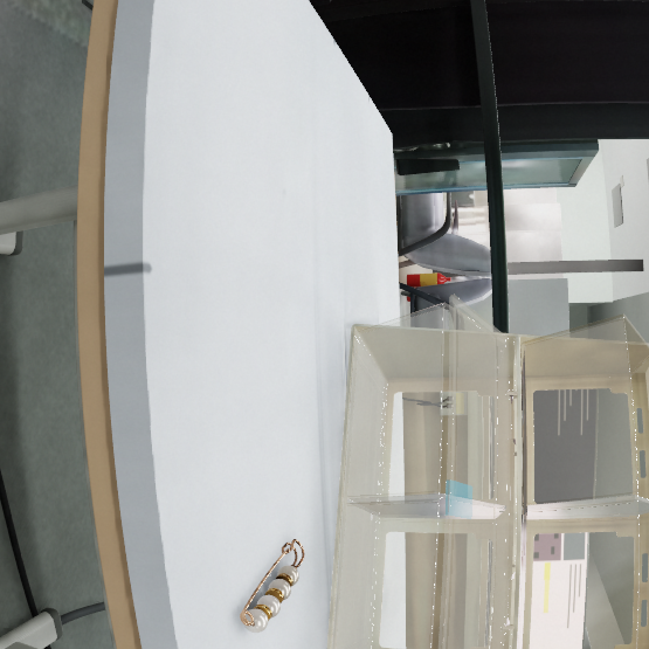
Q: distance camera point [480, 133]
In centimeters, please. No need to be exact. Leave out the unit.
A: 156
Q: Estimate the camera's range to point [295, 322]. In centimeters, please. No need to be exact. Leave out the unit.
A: 32
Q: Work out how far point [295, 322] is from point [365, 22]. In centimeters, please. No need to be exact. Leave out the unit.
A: 146
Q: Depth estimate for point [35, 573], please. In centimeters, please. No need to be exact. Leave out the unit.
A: 92
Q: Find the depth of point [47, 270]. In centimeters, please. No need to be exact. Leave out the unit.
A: 102
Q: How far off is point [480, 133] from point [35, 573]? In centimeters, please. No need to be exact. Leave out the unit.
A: 153
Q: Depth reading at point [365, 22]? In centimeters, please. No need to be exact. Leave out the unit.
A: 150
